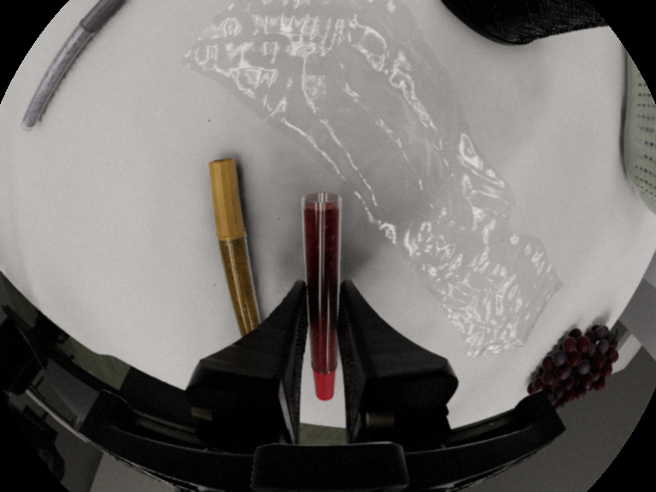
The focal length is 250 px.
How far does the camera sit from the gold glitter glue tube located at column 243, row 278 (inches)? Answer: 4.7
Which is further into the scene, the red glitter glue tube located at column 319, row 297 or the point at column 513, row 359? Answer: point at column 513, row 359
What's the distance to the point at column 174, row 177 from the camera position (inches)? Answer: 4.3
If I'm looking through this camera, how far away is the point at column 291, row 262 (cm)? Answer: 13.2
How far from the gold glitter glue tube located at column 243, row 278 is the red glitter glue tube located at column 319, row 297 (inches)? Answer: 1.7
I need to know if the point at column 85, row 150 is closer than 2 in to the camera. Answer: no
